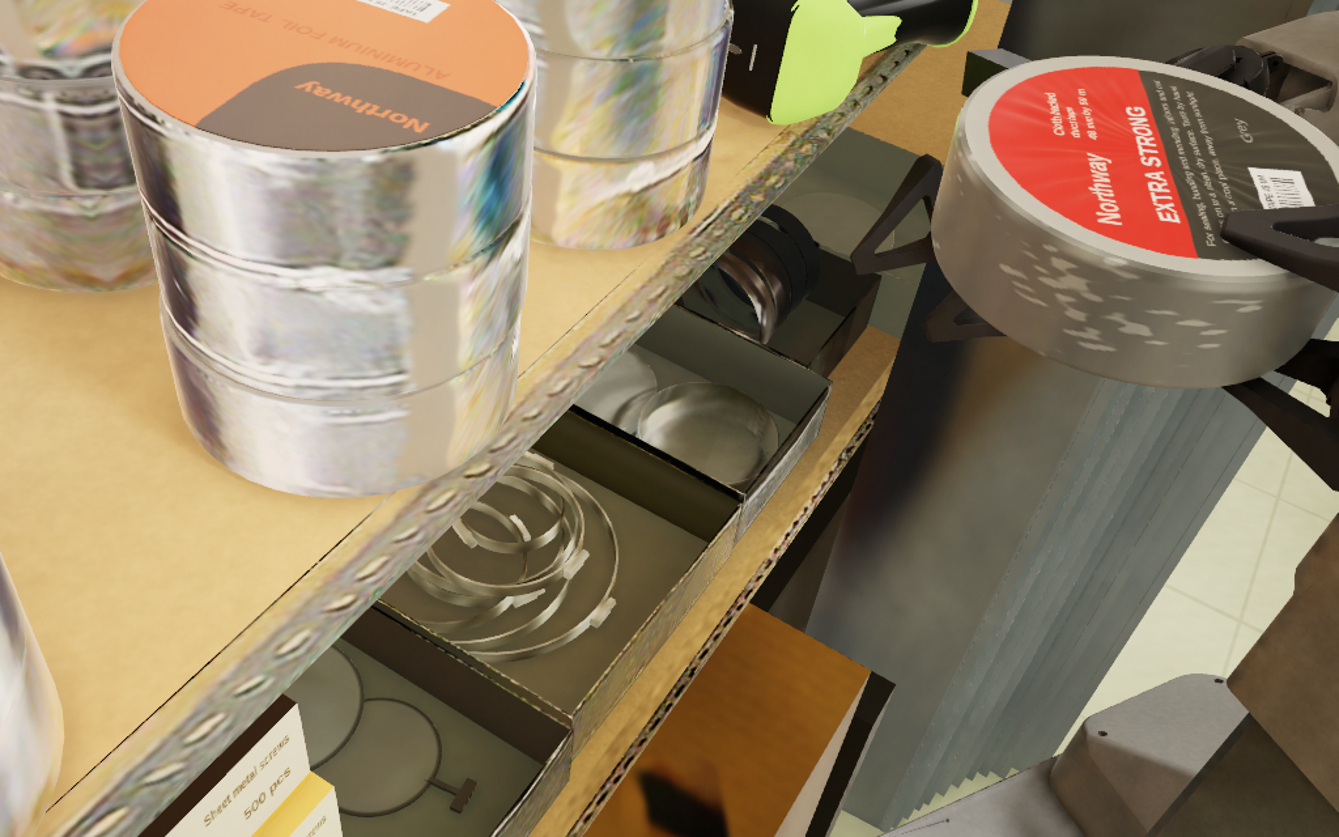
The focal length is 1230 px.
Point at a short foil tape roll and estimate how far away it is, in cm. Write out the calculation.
Location: (369, 338)
Opposite edges: (163, 302), (526, 290)
Size in pixels = √((526 - 163)² + (302 - 290)²) = 363 px
True size ≈ 12.4 cm
Distance = focal length · true size / size in pixels = 1230 · 12.4 / 363 = 42.0 cm
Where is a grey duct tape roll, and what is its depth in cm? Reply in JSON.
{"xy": [1125, 258], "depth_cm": 40.8}
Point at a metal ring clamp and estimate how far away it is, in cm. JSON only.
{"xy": [553, 577], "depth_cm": 101.4}
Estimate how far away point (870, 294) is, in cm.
130.2
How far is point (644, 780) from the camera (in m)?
1.104
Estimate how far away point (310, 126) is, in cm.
36.5
